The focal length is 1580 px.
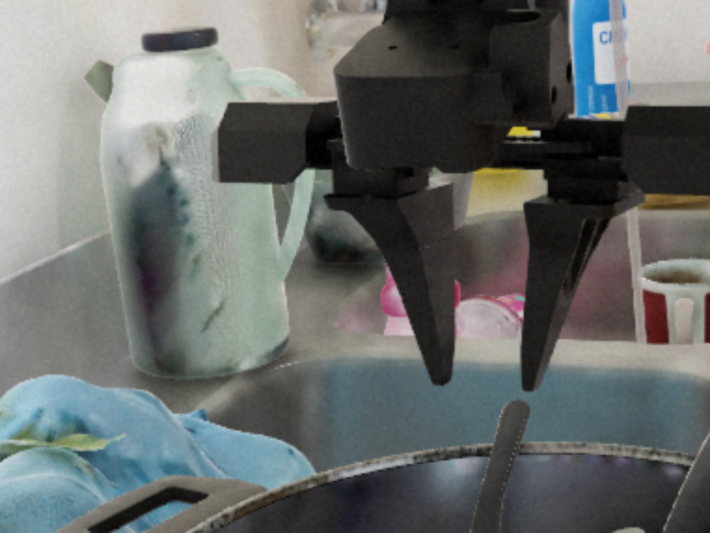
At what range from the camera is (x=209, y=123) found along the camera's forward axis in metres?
1.049

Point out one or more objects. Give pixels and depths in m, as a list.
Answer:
- tall green container (215,317): 1.076 m

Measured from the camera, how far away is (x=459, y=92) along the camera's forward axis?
0.463 meters

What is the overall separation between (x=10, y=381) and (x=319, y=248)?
0.405 metres

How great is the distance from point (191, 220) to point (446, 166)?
1.954 feet

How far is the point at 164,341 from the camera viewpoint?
108.4cm

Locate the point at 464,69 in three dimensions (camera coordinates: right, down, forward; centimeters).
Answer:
(3.2, -5.7, 46.4)

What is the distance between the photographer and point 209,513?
56.9cm

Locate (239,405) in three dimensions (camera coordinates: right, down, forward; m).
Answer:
(-0.079, 0.095, 1.081)

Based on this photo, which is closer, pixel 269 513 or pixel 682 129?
pixel 682 129

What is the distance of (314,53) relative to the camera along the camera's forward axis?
57.55 inches

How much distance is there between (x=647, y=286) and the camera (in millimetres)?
1366

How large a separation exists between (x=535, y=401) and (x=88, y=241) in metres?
0.329

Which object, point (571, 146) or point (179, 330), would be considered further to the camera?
point (179, 330)

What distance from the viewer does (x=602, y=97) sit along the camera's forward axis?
5.783ft

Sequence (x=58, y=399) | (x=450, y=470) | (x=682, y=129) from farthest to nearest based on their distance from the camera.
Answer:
(x=58, y=399)
(x=450, y=470)
(x=682, y=129)

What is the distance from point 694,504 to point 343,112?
0.615ft

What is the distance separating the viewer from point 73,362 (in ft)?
3.574
